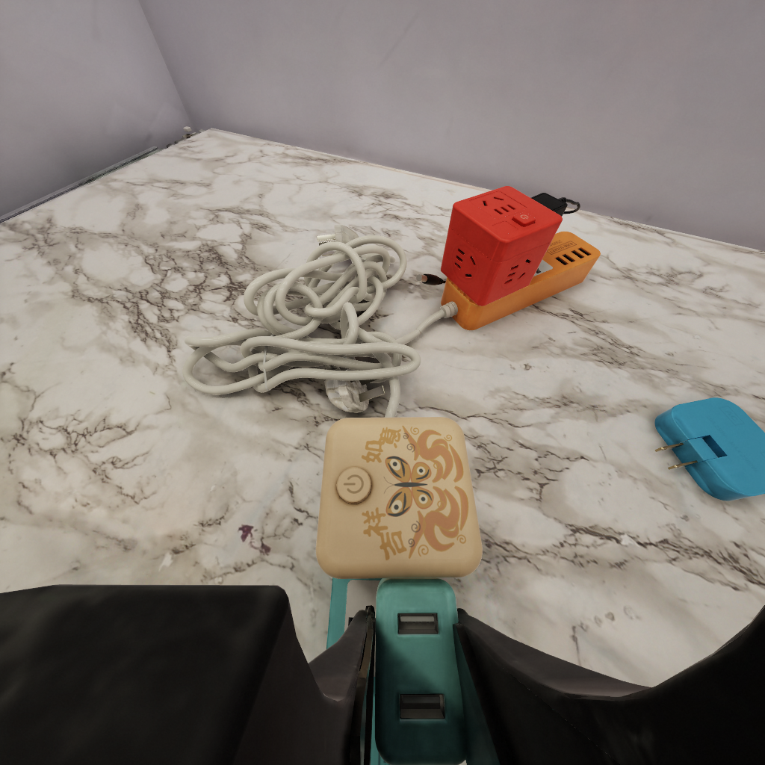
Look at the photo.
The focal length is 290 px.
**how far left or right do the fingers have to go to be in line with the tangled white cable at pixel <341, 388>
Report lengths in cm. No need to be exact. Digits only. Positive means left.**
+4

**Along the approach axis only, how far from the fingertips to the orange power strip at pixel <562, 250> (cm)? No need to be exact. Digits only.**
23

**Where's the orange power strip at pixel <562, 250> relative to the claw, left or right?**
right

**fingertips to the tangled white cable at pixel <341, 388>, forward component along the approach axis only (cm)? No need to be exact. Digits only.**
12

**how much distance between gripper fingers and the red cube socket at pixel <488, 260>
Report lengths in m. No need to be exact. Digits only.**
0.21

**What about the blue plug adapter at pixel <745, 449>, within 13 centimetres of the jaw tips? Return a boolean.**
False

